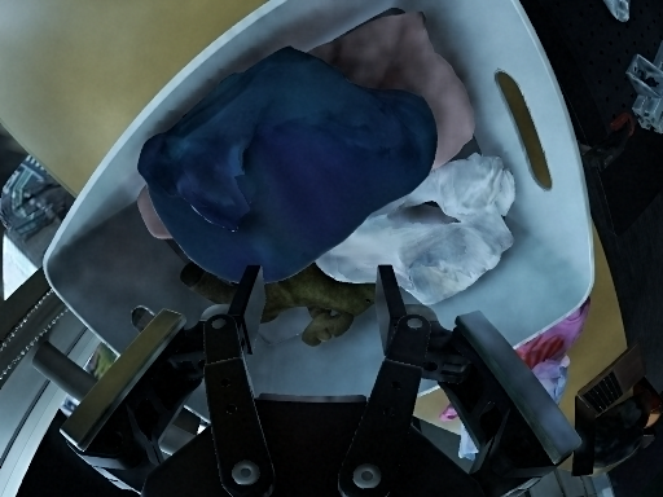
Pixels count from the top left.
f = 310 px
> From where this photo was taken, how far away is pixel [56, 74]? A rough figure will do.
Looks like 9 inches.
> which is nearer, pixel [225, 356] or the electronic equipment at pixel [606, 382]
That's pixel [225, 356].
> which of the dark navy cloth at pixel [275, 180] and pixel [250, 319] does the camera see from farther away
It's the dark navy cloth at pixel [275, 180].
> Find the real distance, not the image one, between pixel [250, 319] and the dark navy cloth at pixel [275, 180]. A rough figure will do.
About 4 inches.
> please estimate depth for pixel [79, 117]
A rough figure will do.
About 10 inches from the camera.
> How far does the camera sit from pixel [51, 357]? A rough figure will do.
9 inches or so.
